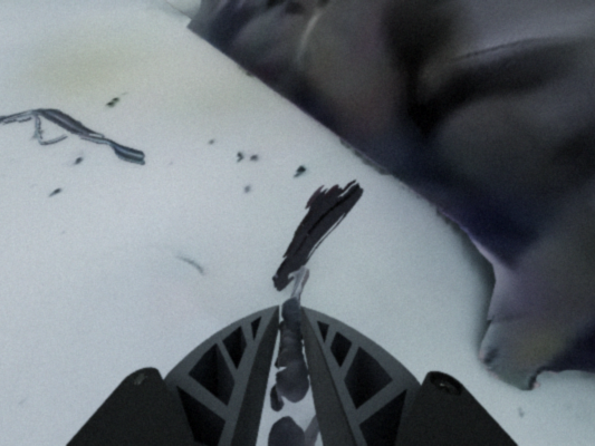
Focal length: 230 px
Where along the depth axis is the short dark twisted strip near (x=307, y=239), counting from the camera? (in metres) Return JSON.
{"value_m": 0.137}
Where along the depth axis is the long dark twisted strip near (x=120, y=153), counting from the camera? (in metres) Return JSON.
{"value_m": 0.234}
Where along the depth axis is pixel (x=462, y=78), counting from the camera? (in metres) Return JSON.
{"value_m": 0.202}
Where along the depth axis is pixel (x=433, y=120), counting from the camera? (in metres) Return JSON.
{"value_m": 0.211}
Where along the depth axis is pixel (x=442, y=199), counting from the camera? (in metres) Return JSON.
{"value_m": 0.213}
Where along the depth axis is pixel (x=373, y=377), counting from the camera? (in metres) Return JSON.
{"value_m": 0.068}
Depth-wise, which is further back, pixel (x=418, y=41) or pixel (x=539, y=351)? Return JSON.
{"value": "pixel (x=418, y=41)"}
